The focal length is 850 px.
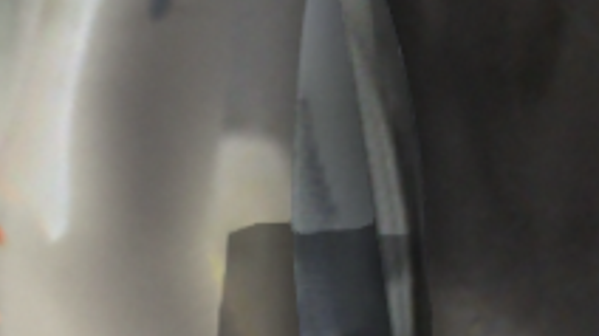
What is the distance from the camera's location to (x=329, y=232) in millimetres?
184

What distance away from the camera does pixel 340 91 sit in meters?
0.19

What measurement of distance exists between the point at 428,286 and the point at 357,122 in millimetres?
40

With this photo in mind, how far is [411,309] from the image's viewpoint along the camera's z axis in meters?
0.18

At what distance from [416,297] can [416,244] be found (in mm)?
11

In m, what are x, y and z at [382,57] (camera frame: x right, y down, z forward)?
(0.018, -0.024, 0.185)

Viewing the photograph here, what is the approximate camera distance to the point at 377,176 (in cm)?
18.1

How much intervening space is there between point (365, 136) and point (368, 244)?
0.02 m

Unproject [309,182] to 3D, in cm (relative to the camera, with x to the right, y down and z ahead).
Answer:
(0.2, 0.3, 18.6)

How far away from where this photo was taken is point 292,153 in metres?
0.19

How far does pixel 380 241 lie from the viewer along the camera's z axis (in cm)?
18.0

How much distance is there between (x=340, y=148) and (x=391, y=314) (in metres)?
0.04

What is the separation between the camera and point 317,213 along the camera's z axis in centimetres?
18.5

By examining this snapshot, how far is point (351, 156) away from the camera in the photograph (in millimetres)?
190

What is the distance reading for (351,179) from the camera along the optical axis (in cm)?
18.8

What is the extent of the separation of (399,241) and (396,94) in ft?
0.10

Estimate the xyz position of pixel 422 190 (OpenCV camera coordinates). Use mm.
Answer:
(27, 5, 183)
